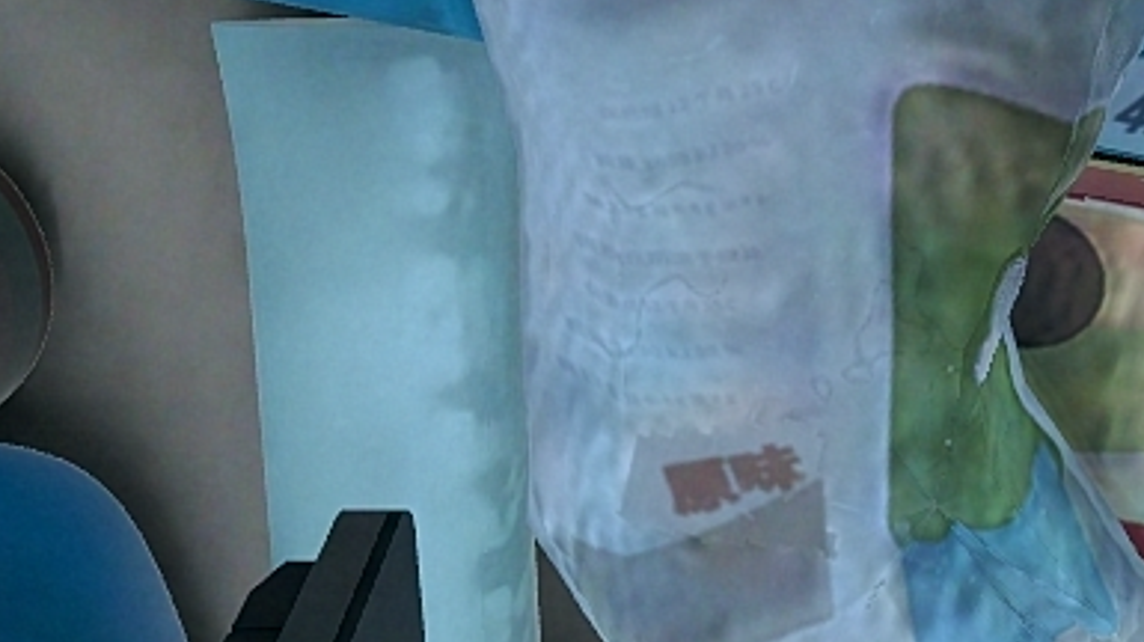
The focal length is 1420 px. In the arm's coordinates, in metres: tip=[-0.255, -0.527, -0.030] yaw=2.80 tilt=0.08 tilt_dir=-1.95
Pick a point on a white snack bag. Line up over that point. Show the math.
White snack bag: at (872, 188)
Spot straight below the gripper: (801, 400)
Error right in the picture ≈ 0.010 m
Error up in the picture ≈ 0.029 m
Picture right, in the arm's axes = (cos(yaw), sin(yaw)) = (cos(2.80), sin(2.80)) = (-0.942, 0.335)
Picture up, in the arm's axes = (-sin(yaw), cos(yaw)) = (-0.335, -0.942)
Move = error right * picture right + error up * picture up = 0.010 * (-0.942, 0.335) + 0.029 * (-0.335, -0.942) = (-0.019, -0.024) m
New position = tip + move = (-0.255, -0.527) + (-0.019, -0.024) = (-0.274, -0.551) m
Length of the move = sqrt((-0.019)^2 + (-0.024)^2) = 0.031 m
Lined up to begin with (within 0.02 m)? 0.031 >= 0.02, so no
